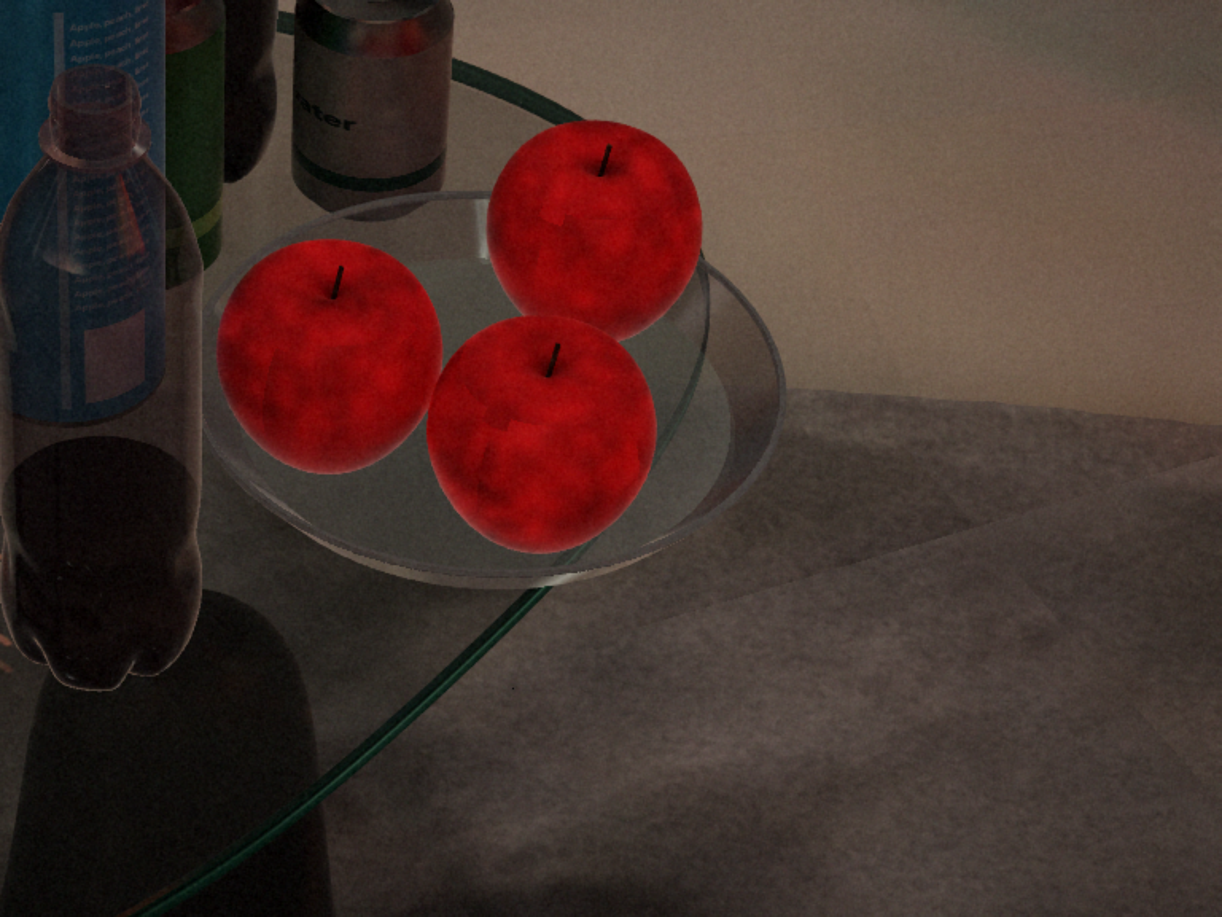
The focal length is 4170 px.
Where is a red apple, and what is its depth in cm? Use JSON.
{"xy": [578, 427], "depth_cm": 135.3}
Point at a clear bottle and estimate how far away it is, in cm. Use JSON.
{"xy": [80, 323], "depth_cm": 123.3}
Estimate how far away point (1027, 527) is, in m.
2.03
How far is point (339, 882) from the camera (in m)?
1.81
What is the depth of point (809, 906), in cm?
182.5
